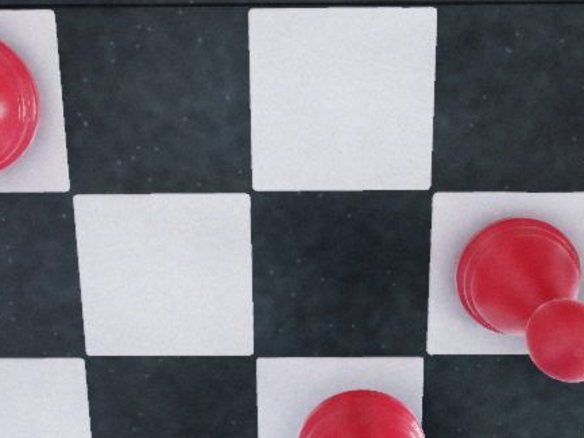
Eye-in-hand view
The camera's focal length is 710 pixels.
- distance camera to pixel (x=244, y=336): 9.1cm
- distance camera to the red pawn @ (x=495, y=276): 8.1cm
- distance camera to pixel (x=285, y=3): 7.9cm
- distance camera to pixel (x=494, y=117): 8.3cm
- distance camera to pixel (x=232, y=212): 8.6cm
- distance camera to pixel (x=290, y=50): 8.1cm
